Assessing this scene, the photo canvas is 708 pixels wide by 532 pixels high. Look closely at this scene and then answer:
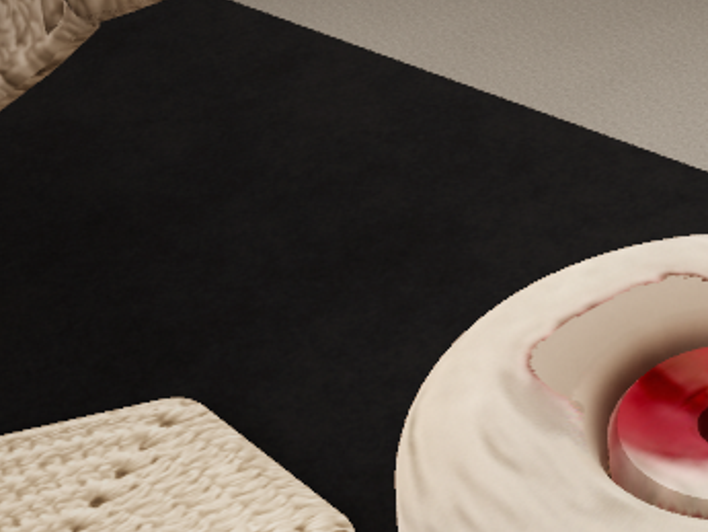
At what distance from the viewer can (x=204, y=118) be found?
68.8cm

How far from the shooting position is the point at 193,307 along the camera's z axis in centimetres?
59.0

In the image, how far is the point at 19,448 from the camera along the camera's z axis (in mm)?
538

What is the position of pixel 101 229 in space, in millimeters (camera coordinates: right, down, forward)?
(-88, -13, 638)

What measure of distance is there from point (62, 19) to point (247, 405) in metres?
0.133

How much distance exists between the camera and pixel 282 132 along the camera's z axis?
669 mm

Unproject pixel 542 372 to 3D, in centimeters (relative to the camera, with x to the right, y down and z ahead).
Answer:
(2.7, 1.6, 25.8)

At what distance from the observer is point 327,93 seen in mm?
687

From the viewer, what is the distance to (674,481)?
9.37 inches

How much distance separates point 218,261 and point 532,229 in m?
0.106

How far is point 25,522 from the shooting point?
0.511 m

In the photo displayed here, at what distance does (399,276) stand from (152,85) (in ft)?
0.585

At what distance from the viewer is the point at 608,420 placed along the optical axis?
10.16 inches

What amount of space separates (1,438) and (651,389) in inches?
12.96
